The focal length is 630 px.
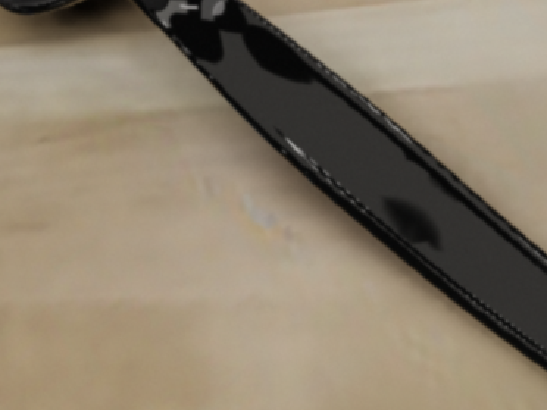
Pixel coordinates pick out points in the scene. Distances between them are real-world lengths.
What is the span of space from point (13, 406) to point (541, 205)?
0.132m

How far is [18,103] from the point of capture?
18.3 centimetres

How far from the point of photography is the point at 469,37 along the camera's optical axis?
16.3 centimetres

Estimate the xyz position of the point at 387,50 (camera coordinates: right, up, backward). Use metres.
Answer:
(0.030, 0.040, -0.166)

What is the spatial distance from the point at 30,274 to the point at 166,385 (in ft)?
0.158

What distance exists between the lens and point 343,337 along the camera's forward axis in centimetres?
14.0

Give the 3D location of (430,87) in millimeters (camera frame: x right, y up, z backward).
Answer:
(39, 29, -160)

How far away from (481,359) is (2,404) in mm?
112

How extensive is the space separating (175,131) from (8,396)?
78 millimetres

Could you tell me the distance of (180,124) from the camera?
17.0 cm

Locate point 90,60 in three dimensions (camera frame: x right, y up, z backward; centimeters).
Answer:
(-5.2, 4.1, -18.4)

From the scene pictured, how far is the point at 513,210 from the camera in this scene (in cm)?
14.4

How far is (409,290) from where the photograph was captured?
14.1 centimetres

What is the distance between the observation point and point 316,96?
14.9 centimetres

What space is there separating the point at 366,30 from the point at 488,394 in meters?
0.097

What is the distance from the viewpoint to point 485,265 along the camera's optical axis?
13.7 centimetres

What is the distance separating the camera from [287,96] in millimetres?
149
